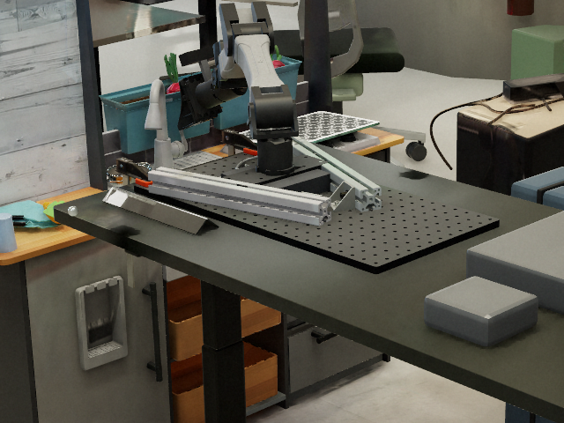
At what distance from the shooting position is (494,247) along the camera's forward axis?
224.6cm

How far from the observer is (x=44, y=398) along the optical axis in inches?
116.06

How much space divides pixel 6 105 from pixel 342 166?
765mm

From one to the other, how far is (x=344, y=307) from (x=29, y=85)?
3.689 feet

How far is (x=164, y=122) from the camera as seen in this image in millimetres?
3243

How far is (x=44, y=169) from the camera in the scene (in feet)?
10.220

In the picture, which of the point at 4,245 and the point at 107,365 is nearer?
the point at 4,245

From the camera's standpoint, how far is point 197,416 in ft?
10.701

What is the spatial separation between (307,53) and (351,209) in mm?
1113

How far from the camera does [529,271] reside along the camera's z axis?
216.3cm

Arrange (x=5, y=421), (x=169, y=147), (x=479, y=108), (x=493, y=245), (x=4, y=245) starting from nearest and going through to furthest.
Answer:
(x=493, y=245) → (x=4, y=245) → (x=5, y=421) → (x=169, y=147) → (x=479, y=108)

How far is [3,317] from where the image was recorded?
2.928 metres

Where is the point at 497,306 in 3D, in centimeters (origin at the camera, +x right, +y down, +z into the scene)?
(29.7, 13.1, 205.5)

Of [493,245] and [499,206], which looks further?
[499,206]

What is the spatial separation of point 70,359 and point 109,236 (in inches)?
20.27

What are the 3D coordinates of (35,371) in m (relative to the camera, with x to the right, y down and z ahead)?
(-0.482, 0.313, 2.918)

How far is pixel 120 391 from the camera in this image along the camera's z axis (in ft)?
10.080
